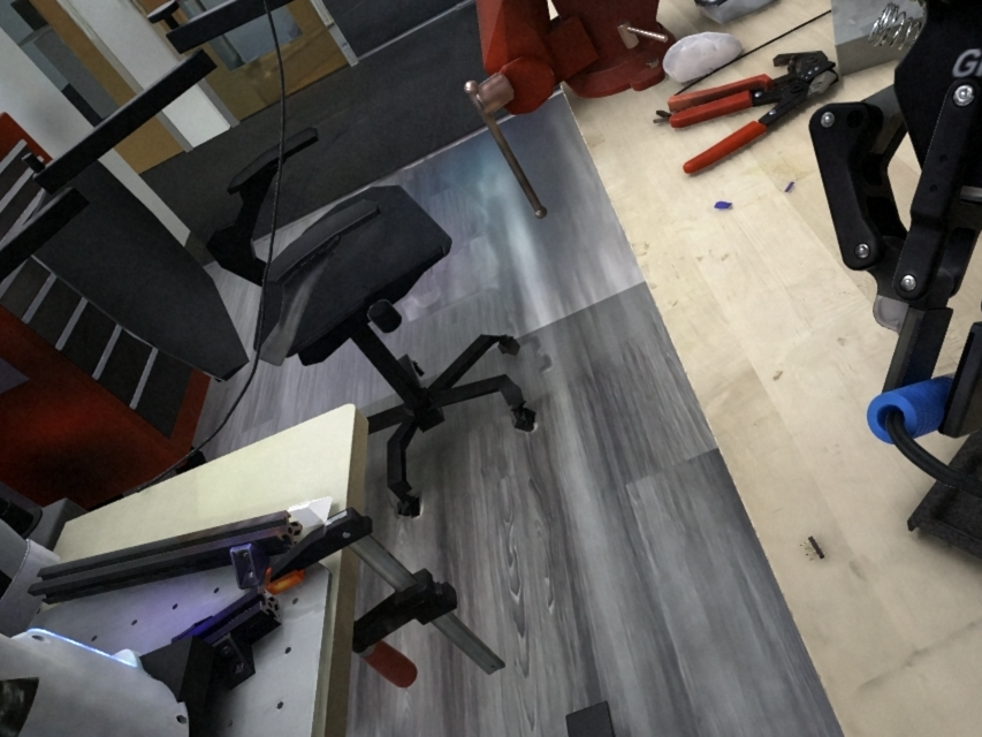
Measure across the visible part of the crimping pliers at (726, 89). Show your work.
Real size ~ 16.3 cm
Endpoints: (669, 110), (825, 54)
Size in the image = sqrt((825 - 669)**2 + (110 - 54)**2) = 166 px
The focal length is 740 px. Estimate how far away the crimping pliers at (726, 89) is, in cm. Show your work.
Distance from the camera = focal length * real size / size in the image = 740 * 16.3 / 166 = 72.7 cm
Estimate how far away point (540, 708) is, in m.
1.40
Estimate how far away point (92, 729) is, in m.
0.42
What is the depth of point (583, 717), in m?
1.27
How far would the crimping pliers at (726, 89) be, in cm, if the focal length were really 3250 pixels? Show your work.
Distance from the camera = focal length * real size / size in the image = 3250 * 16.3 / 166 = 319.1 cm
